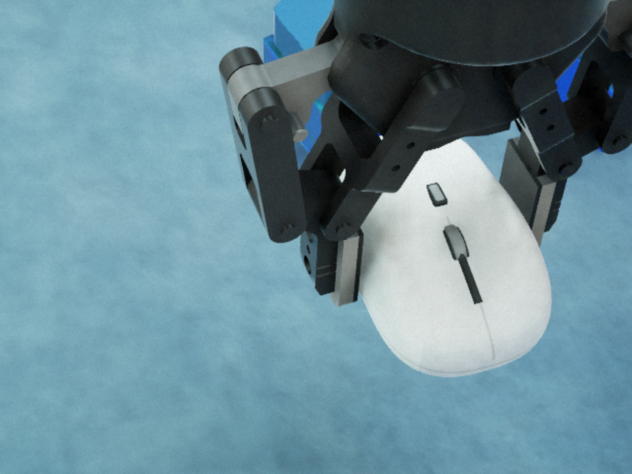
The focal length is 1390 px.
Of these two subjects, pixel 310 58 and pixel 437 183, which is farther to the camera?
pixel 437 183

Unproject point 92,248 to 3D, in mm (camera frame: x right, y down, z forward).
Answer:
(-97, 5, 601)

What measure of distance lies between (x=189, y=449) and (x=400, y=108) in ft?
0.677

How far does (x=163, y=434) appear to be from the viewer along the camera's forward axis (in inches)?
21.39

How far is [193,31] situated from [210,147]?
0.079 metres

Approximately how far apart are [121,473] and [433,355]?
16.2 cm

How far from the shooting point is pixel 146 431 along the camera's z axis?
54.4cm

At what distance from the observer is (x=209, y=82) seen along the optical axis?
2.182ft

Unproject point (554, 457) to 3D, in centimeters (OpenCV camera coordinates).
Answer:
(9.3, 8.6, 53.9)

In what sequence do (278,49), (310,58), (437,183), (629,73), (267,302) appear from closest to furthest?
(310,58) < (629,73) < (437,183) < (267,302) < (278,49)

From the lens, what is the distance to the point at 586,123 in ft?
1.430

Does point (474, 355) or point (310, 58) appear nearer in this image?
point (310, 58)

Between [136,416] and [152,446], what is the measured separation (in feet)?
0.051

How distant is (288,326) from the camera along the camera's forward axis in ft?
1.891

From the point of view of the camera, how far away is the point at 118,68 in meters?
0.670

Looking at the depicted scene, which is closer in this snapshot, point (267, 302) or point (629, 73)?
point (629, 73)

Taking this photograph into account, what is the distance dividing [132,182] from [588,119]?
0.253 metres

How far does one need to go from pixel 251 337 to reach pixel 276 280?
0.031 m

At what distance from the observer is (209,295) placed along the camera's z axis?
0.586m

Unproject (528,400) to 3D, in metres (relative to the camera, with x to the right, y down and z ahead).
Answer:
(0.085, 0.065, 0.556)

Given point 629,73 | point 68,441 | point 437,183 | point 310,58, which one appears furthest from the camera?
point 68,441

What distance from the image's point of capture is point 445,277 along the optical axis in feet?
1.419

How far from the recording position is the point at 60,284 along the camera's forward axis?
0.588 m
